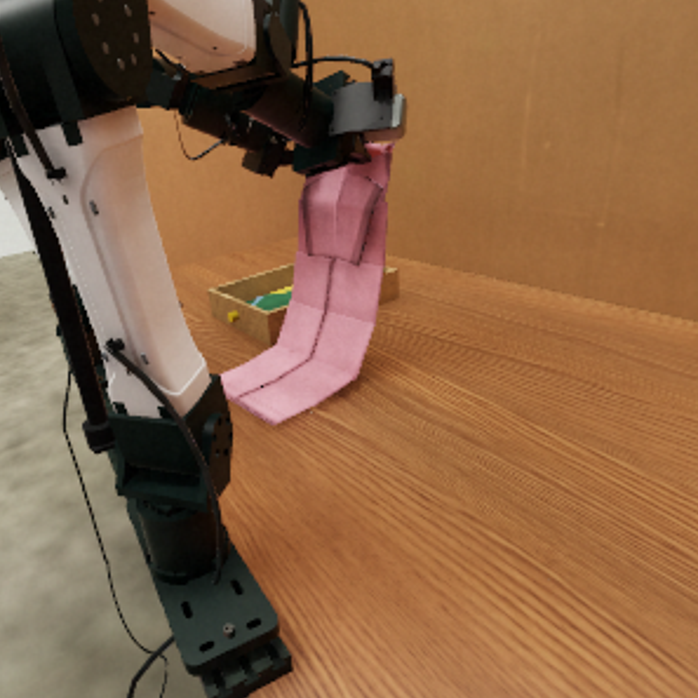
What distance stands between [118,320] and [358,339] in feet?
1.45

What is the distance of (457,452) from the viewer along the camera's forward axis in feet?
1.93

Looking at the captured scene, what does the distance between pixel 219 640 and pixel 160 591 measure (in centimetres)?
6.7

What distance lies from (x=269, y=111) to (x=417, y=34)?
0.68m

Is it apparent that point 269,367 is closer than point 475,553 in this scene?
No

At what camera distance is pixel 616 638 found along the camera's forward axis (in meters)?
0.40

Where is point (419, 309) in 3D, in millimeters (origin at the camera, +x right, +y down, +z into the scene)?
(92, -68, 980)

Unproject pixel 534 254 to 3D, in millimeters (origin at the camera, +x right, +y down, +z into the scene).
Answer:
(285, -161, 1026)

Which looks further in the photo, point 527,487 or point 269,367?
point 269,367

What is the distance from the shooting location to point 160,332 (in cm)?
32.3

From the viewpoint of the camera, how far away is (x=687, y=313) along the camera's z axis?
34.33 inches

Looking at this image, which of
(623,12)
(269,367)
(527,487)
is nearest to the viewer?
(527,487)

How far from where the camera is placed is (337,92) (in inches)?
23.20

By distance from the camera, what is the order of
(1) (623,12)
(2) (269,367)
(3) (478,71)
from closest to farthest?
1. (2) (269,367)
2. (1) (623,12)
3. (3) (478,71)

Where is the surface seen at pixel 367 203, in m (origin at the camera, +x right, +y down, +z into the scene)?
(0.002, -0.182, 0.684)

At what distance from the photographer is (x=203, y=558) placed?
0.38 metres

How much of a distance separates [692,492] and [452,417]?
213 mm

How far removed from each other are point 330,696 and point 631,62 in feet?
2.82

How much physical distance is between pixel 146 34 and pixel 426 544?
0.43 meters

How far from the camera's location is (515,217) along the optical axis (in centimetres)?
103.1

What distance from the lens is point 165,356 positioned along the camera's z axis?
32.7 cm

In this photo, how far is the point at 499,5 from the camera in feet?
3.07

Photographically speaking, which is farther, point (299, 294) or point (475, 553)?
point (299, 294)
